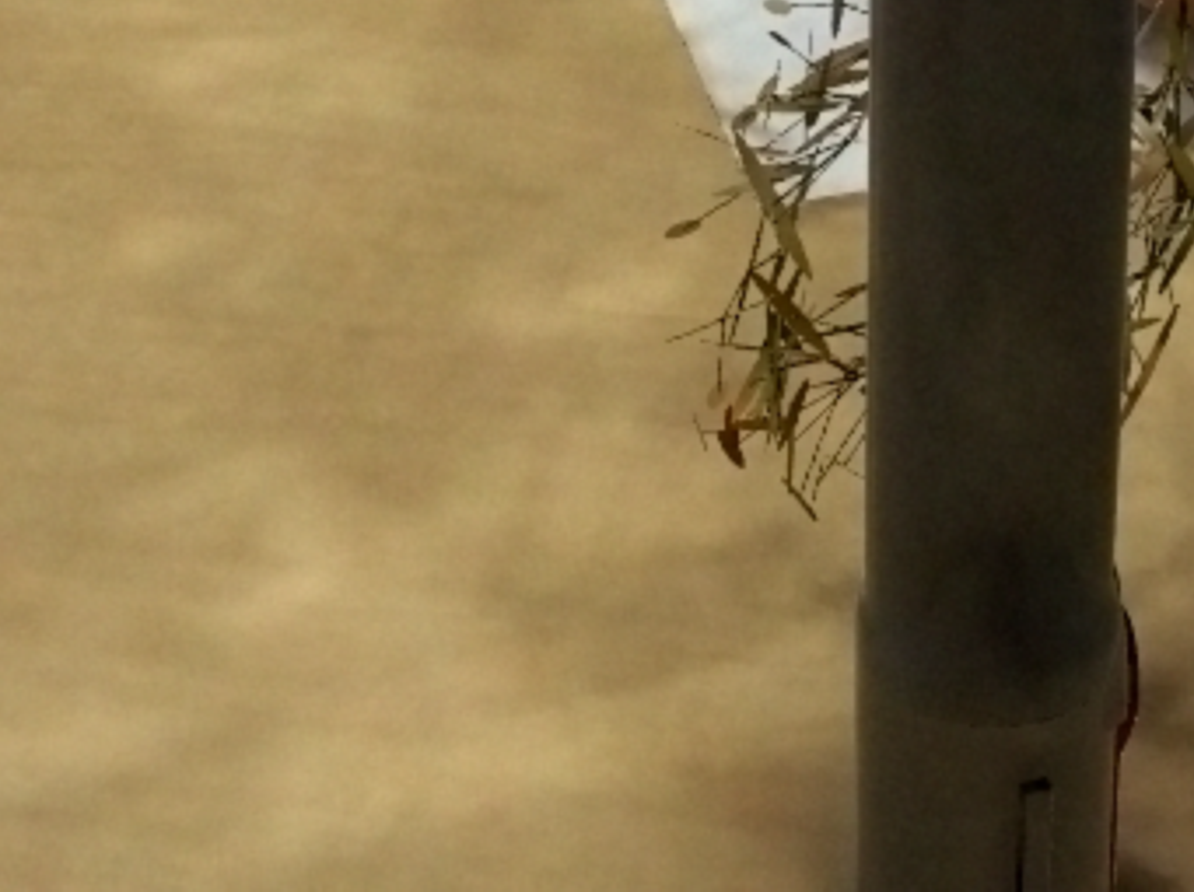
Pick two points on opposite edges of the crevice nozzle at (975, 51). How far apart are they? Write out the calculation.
True span ≈ 3.1 cm
Opposite edges: (868, 49), (1133, 54)
Span in the image = √((1133 - 868)² + (54 - 49)²) = 265 px
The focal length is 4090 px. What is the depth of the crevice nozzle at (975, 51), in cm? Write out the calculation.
Depth = focal length × true span / span in the image = 4090 × 3.1 / 265 = 47.8 cm
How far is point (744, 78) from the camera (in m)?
0.732
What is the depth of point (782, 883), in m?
0.562
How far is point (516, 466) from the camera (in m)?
0.644
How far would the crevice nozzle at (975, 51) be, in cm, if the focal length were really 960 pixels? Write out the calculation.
Depth = focal length × true span / span in the image = 960 × 3.1 / 265 = 11.2 cm
